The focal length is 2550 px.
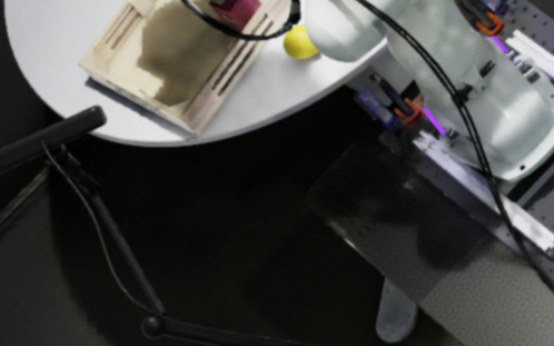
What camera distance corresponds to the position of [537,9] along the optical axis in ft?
12.554

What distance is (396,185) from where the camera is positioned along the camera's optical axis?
149.99 inches

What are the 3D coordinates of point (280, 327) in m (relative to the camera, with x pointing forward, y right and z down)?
(4.799, 0.007, 0.291)

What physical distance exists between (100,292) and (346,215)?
1.341 meters

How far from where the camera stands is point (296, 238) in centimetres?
489.3

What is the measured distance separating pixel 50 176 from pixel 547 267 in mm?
1936

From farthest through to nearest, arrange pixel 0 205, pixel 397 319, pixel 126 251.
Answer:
pixel 0 205 → pixel 397 319 → pixel 126 251

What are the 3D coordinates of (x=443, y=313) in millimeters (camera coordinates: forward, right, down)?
(3643, 237, 200)

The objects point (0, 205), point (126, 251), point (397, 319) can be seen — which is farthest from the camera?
point (0, 205)

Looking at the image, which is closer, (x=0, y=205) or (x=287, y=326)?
(x=287, y=326)

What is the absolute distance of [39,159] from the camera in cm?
526.7

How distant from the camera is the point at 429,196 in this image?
3766mm

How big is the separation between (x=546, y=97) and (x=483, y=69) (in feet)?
0.423

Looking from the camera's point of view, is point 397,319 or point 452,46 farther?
point 397,319

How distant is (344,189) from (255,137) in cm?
123.8

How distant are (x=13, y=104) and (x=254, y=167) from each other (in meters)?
0.515

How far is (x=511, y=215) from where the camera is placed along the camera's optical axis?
11.885 ft

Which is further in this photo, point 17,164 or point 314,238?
point 314,238

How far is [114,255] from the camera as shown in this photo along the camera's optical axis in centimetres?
511.3

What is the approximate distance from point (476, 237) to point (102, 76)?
82.8cm

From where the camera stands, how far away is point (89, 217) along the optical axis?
520.2 cm

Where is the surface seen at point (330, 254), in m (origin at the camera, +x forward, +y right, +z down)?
(4.830, 0.102, 0.154)

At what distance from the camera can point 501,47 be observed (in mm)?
3687
